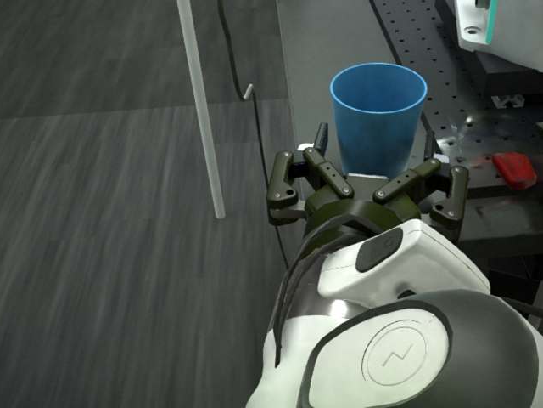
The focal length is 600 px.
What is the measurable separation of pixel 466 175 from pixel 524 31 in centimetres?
18.2

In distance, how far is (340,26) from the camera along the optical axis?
74.7 cm

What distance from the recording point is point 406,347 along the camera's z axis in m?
0.239

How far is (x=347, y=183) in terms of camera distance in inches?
17.08

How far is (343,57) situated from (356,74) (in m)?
0.193

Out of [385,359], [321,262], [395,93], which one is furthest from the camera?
[395,93]

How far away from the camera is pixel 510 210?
48.2cm

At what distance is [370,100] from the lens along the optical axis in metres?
0.521

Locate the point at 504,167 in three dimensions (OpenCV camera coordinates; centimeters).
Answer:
(19.3, -3.1, 49.0)

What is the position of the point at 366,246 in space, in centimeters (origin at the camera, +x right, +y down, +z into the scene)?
(5.3, 2.4, 33.4)

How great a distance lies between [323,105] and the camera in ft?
2.020

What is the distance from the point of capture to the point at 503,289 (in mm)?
774

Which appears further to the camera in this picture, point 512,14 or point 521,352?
point 512,14

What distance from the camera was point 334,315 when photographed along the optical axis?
32.1cm

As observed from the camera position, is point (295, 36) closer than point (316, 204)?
No

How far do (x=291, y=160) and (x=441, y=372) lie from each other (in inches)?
10.60

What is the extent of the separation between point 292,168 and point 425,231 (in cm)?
17.9
